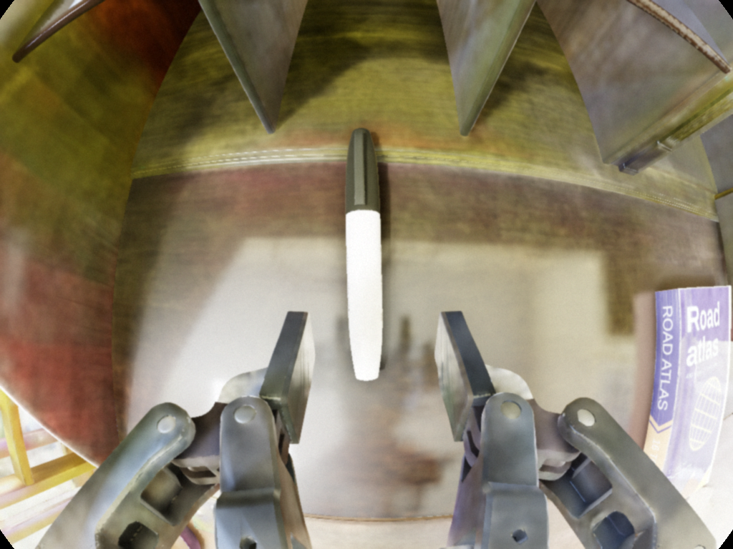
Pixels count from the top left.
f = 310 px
- Camera-to-white marker at x=368, y=331 range? [meters] Just the number.
= 0.146
- How far does the camera sit from point x=123, y=397? [meters] Just the number.
= 0.157
- Which one is less deep in the scene, point x=471, y=423 or point x=504, y=527?
= point x=504, y=527
- From where this photo was taken, how far away is point x=389, y=155? [meters] Just the number.
= 0.174
- Compute the depth of point x=140, y=269 in camera coordinates. [meters] Just the number.
= 0.170
